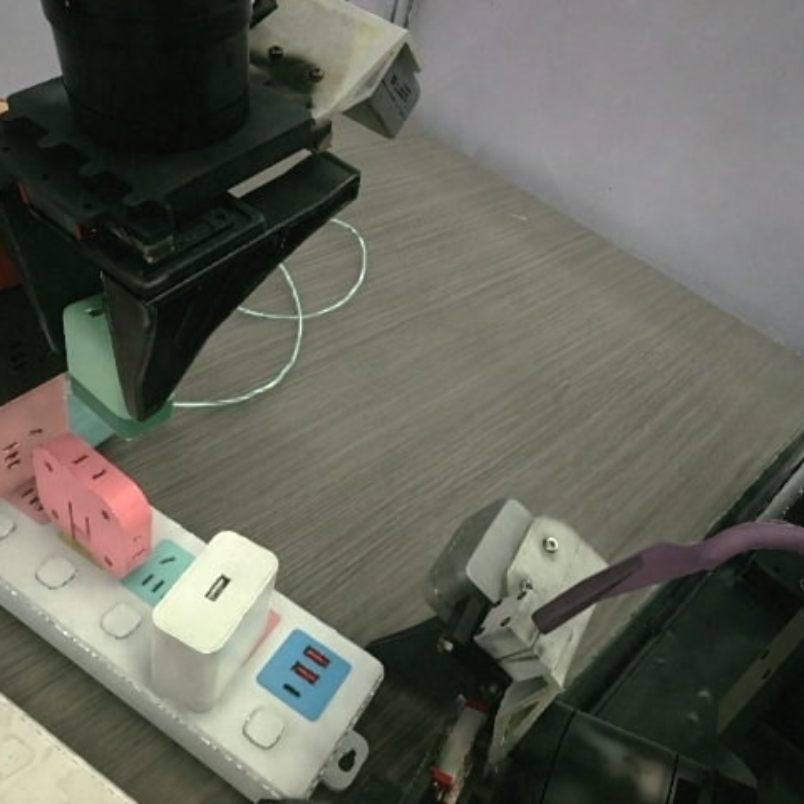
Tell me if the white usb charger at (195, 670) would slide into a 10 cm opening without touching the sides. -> Yep
